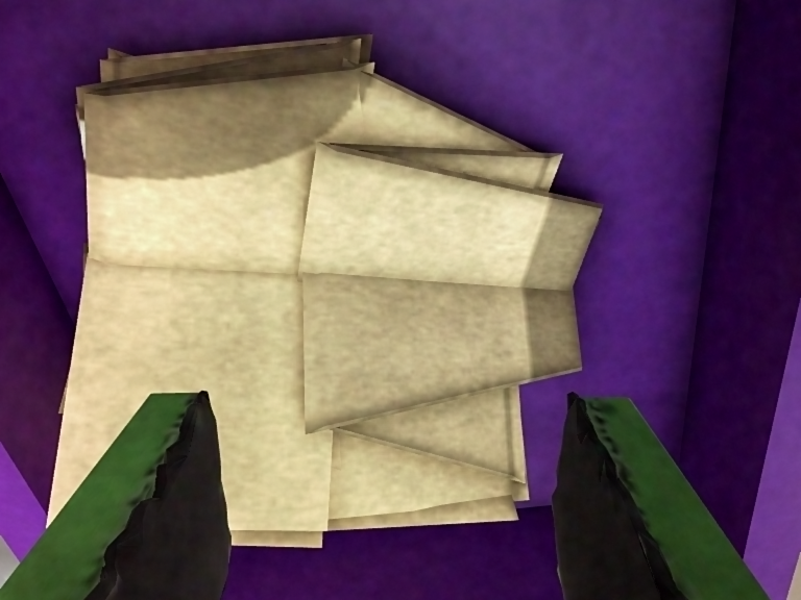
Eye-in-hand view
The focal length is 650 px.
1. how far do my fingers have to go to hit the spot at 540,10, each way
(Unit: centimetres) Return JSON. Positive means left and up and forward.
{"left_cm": -4.7, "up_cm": 6.4, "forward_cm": 16.6}
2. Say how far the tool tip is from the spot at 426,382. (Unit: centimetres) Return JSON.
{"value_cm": 14.7}
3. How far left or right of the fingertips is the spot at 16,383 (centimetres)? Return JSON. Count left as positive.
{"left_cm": 13.5}
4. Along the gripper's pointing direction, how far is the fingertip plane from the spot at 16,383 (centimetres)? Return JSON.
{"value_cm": 14.7}
